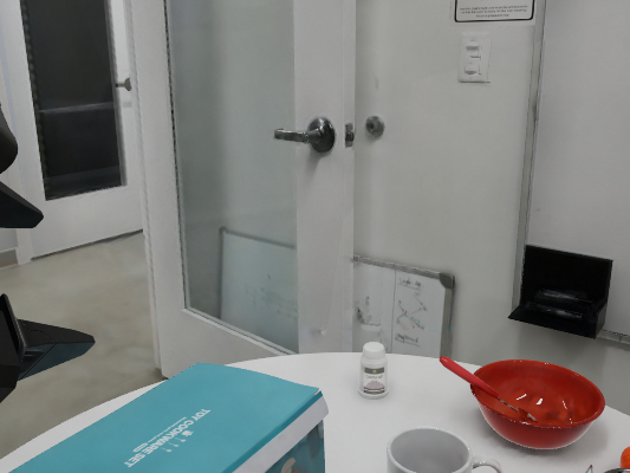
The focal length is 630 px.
Q: Which is farther away in this picture, the white bottle at <375, 362> or the black open holder at <558, 305>?
A: The black open holder.
Q: From the camera, how far is the red utensil at <455, 369>?
A: 0.8 m.
Q: What distance is the spot at <521, 45> from the camera at?
A: 1.5 m.
